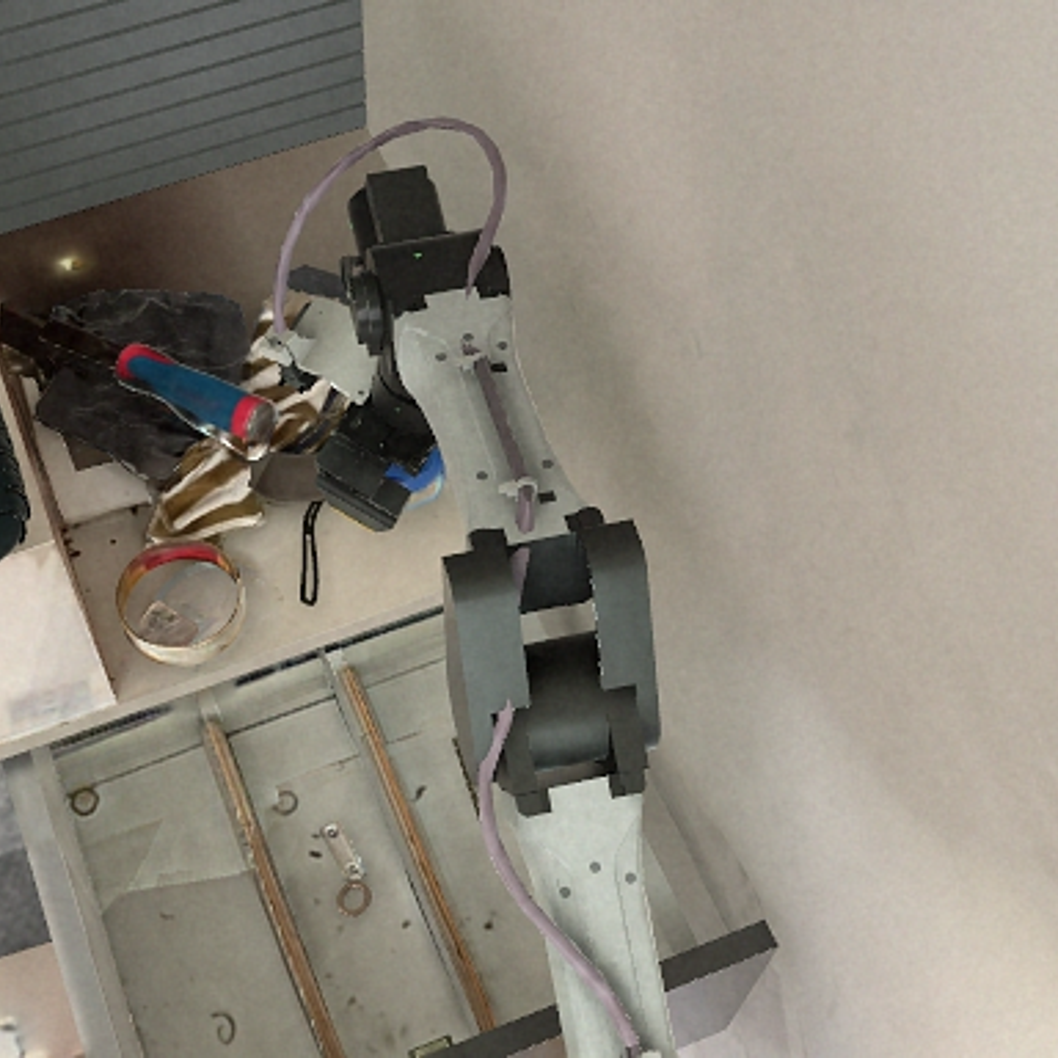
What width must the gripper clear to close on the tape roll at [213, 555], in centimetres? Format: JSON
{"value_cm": 9.0}
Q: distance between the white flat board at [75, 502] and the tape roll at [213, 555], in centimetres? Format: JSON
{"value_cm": 10.8}
